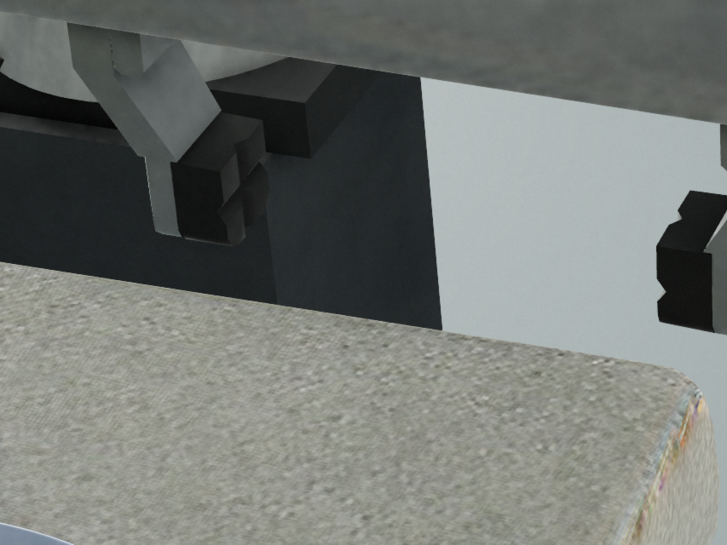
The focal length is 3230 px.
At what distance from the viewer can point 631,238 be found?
2299mm

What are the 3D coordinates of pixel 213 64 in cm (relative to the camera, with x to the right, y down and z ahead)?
(-5.4, -7.5, 115.8)

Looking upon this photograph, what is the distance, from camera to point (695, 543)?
814 mm

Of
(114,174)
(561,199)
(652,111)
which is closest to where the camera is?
(652,111)

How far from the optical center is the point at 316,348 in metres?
0.834

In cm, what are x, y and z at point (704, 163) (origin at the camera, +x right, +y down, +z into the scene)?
(25.1, -8.1, 237.8)

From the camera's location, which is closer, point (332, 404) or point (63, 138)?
point (332, 404)

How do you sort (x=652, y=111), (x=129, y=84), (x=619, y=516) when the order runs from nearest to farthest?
(x=652, y=111) < (x=129, y=84) < (x=619, y=516)

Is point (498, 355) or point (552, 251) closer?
point (498, 355)

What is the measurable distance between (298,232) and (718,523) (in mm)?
877

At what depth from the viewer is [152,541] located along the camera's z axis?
2.530 feet

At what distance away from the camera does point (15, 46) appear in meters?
1.178

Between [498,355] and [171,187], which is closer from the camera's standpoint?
[171,187]

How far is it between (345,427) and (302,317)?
2.07 inches

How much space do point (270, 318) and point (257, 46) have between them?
32.9 centimetres

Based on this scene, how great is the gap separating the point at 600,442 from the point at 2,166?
0.462 meters

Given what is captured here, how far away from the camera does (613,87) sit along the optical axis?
49.9 cm

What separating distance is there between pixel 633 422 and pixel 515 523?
49 mm

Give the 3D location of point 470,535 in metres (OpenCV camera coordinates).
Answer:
(0.025, 0.062, 0.762)

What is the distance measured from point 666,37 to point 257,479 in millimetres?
319

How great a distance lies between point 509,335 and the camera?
2.210 m

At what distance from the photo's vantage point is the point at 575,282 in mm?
2258

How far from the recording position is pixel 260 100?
1.147 metres
